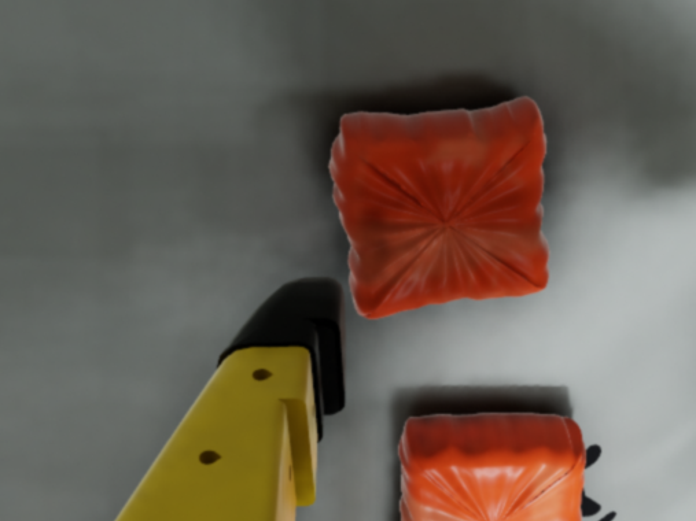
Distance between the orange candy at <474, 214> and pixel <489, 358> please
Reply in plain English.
The straight-line distance between the orange candy at <474, 214> and pixel <489, 358> is 0.025 metres.
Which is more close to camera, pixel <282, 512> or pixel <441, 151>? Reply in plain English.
Of pixel <441, 151> and pixel <282, 512>, the one nearer the lens is pixel <282, 512>.
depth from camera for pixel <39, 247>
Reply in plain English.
From the viewpoint of this photo, pixel <39, 247> is 0.139 metres away.
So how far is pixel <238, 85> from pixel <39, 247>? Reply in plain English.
The Euclidean distance from pixel <238, 85> to pixel <39, 247> measures 0.028 metres.
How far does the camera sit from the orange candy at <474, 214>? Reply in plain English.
Relative to the camera, the orange candy at <474, 214> sits at a depth of 0.129 metres.
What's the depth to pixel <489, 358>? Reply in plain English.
Pixel <489, 358> has a depth from the camera of 0.148 metres.
